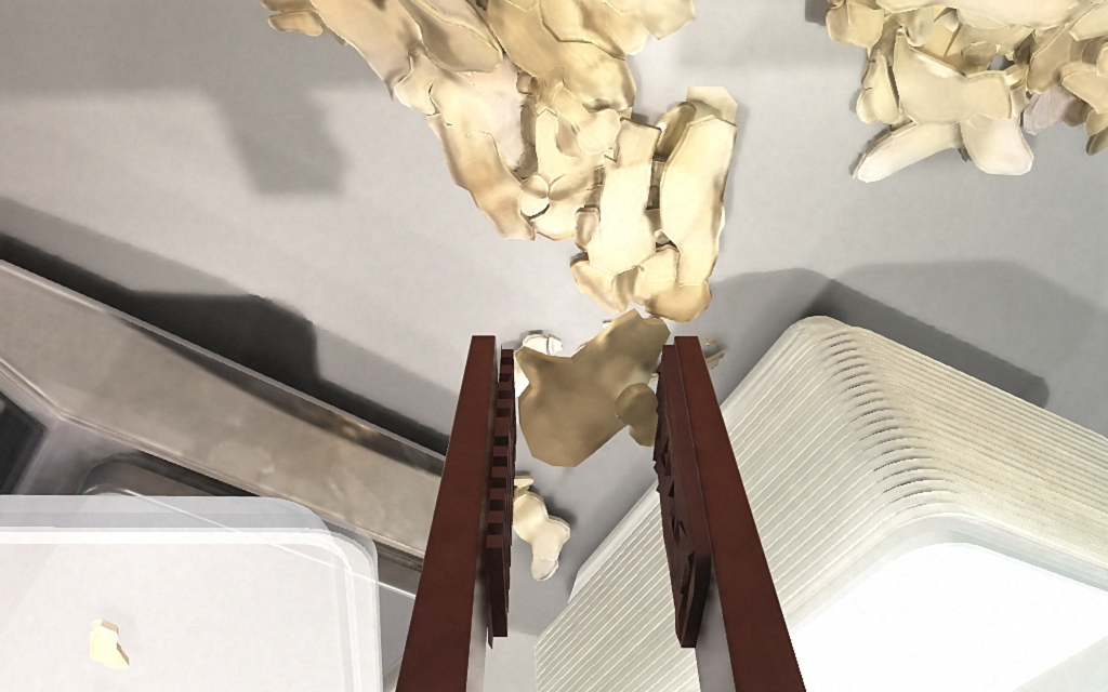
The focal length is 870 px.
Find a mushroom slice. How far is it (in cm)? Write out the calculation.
Location: (605, 396)
Edge pixels: (518, 410), (651, 375)
Size in pixels = sqrt((651 - 518)^2 + (410 - 375)^2) = 138 px
True size ≈ 2.3 cm
Distance from the camera = focal length * true size / size in pixels = 870 * 2.3 / 138 = 14.5 cm
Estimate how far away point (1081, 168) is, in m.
0.322
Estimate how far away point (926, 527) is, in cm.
24.9
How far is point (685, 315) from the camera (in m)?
0.347
